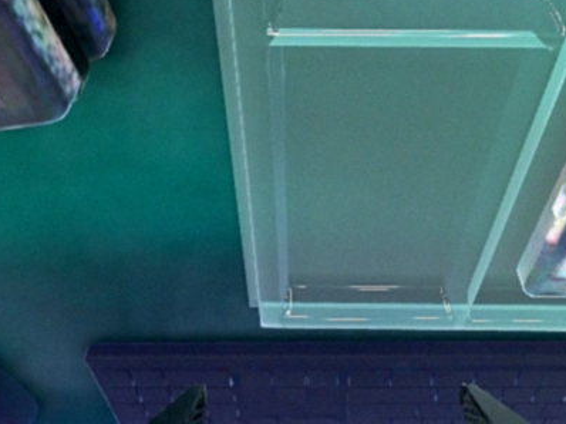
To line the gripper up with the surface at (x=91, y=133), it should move 82 millimetres left and 27 millimetres up.
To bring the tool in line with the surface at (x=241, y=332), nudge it left.
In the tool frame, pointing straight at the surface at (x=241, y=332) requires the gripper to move down.
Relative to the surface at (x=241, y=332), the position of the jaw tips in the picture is lower.
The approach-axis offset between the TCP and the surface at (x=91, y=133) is 93 millimetres.
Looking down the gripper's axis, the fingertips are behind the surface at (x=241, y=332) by 142 millimetres.
